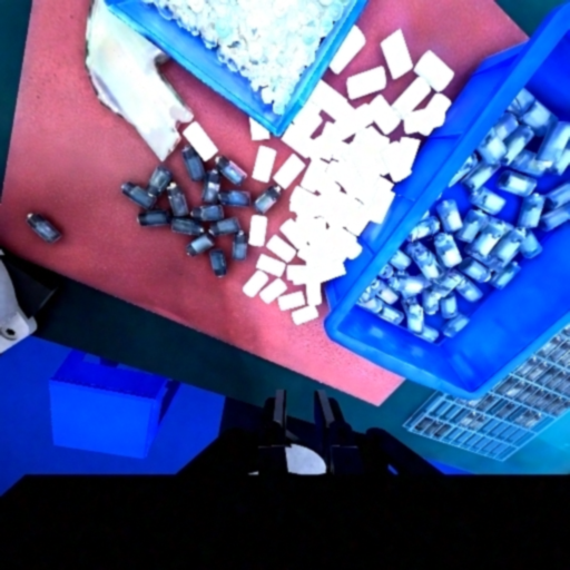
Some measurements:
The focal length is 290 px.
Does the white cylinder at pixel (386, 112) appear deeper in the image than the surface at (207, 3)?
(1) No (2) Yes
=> (2)
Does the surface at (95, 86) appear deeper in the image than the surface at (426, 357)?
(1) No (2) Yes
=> (1)
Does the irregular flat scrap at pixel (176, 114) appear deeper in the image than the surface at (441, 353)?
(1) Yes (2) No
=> (2)
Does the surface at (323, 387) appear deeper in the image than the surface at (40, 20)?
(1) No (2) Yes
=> (2)
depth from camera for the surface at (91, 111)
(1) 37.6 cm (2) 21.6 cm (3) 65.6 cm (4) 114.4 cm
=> (2)
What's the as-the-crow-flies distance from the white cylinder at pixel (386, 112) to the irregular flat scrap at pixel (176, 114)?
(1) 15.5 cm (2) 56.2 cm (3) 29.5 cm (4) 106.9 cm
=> (1)
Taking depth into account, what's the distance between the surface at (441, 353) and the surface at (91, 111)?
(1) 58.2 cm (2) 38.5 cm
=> (2)
